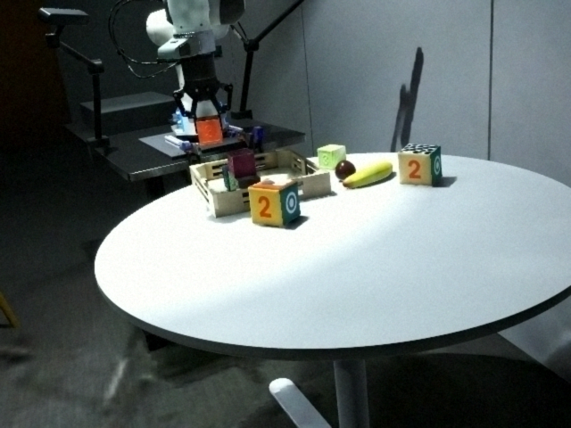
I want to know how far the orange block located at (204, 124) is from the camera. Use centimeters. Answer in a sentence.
In this image, the depth of the orange block located at (204, 124) is roughly 133cm.
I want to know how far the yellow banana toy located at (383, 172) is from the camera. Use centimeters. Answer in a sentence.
In this image, the depth of the yellow banana toy located at (383, 172) is roughly 142cm.
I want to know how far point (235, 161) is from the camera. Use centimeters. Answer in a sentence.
In this image, the depth of point (235, 161) is roughly 135cm.
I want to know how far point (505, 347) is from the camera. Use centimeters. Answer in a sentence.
In this image, the depth of point (505, 347) is roughly 196cm.
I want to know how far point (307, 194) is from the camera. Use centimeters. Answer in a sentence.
In this image, the depth of point (307, 194) is roughly 135cm.
